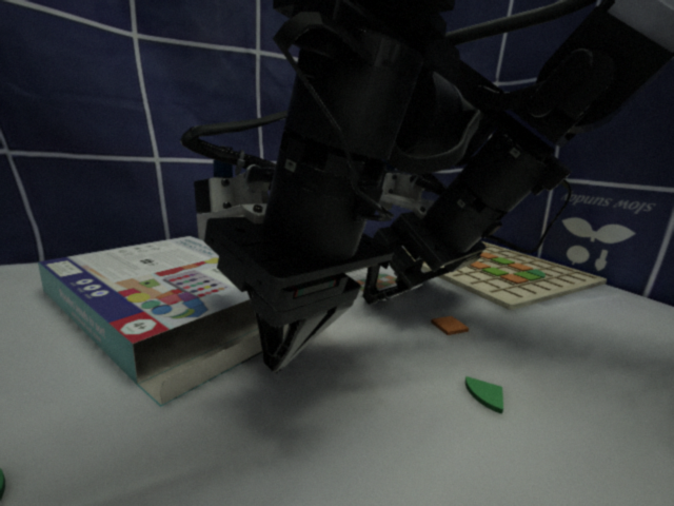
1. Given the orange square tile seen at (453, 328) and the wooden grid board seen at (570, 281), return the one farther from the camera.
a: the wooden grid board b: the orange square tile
a
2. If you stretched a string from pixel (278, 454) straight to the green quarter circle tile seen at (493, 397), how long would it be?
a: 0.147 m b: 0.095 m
a
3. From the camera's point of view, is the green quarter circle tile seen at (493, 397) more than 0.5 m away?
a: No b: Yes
a
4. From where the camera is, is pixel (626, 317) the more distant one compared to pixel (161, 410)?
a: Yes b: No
a
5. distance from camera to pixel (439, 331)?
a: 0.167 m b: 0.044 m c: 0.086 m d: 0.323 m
d
